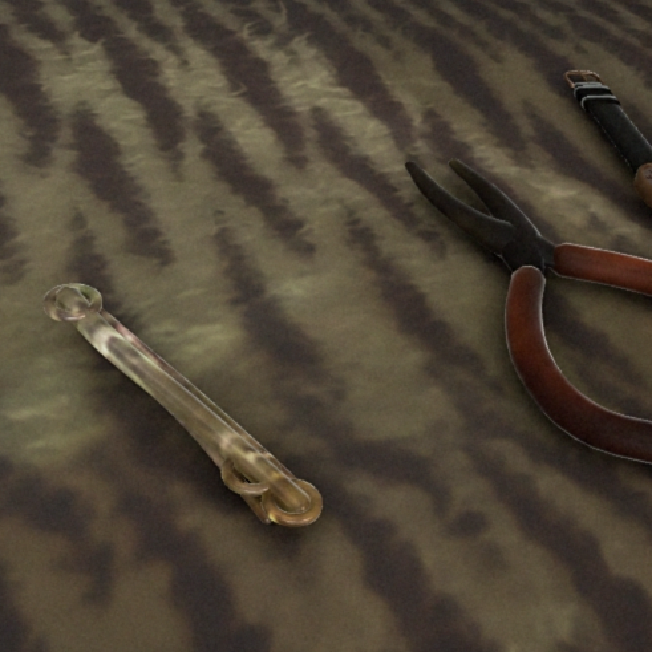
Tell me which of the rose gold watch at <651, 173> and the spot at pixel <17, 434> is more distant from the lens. Of the rose gold watch at <651, 173> and the spot at pixel <17, 434>, the one with the larger depth is the rose gold watch at <651, 173>.
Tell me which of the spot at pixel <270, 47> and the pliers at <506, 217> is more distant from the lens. Of the spot at pixel <270, 47> and the pliers at <506, 217>, the one with the larger depth is the spot at pixel <270, 47>.
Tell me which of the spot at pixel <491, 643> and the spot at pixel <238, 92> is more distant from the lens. Of the spot at pixel <491, 643> and the spot at pixel <238, 92>, the one with the larger depth is the spot at pixel <238, 92>.
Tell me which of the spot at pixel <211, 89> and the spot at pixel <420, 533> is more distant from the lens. Of the spot at pixel <211, 89> and the spot at pixel <420, 533>, the one with the larger depth is the spot at pixel <211, 89>.
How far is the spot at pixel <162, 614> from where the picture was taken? The spot at pixel <162, 614> sits 176 millimetres from the camera.
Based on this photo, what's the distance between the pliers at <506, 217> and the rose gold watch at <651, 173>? The estimated distance from the rose gold watch at <651, 173> to the pliers at <506, 217> is 57 millimetres.
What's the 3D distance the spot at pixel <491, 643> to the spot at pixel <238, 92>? As the crow flies, the spot at pixel <491, 643> to the spot at pixel <238, 92> is 207 millimetres.
